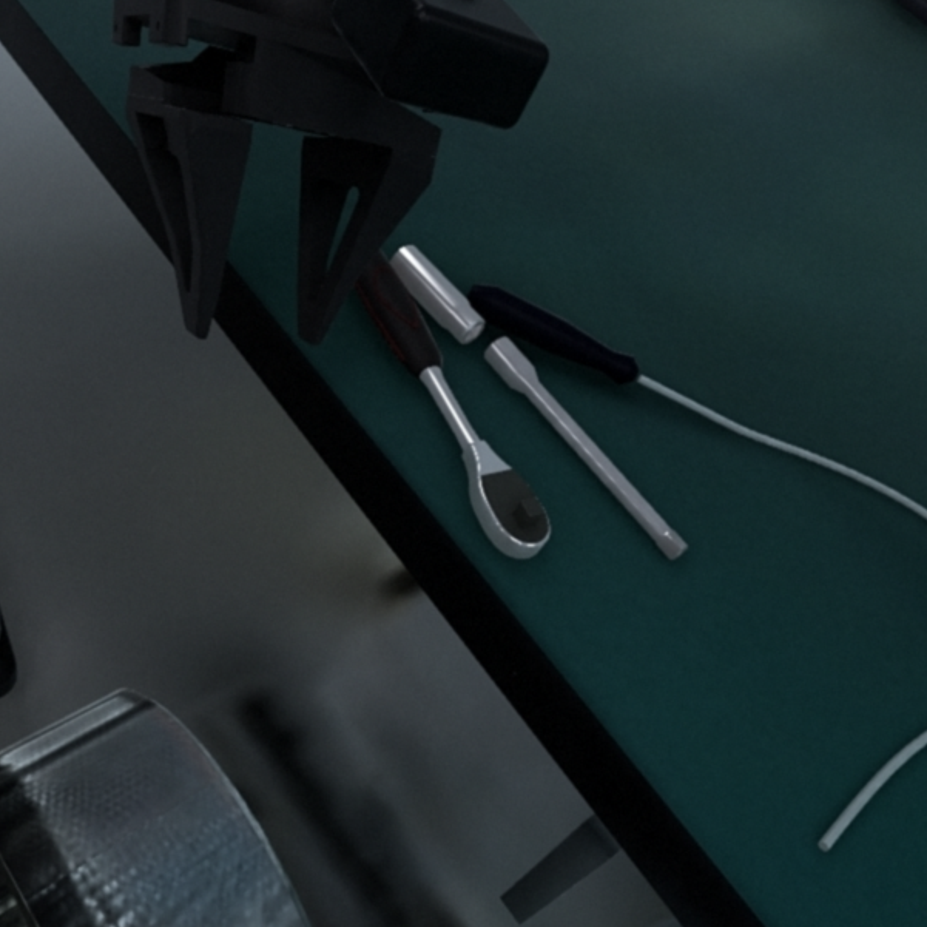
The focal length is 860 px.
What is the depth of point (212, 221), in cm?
26.8
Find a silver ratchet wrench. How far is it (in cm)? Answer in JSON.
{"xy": [514, 508], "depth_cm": 40.1}
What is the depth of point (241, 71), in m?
0.251
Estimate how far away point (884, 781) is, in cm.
38.7
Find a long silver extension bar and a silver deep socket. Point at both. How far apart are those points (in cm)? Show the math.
Long silver extension bar: at (671, 543), depth: about 42.8 cm
Silver deep socket: at (440, 296), depth: about 47.5 cm
Offset in the image plane: about 17.6 cm
Depth offset = 47.5 - 42.8 = 4.7 cm
Straight-line distance = sqrt(offset in the image plane^2 + depth offset^2) = sqrt(17.6^2 + 4.7^2) = 18.2 cm
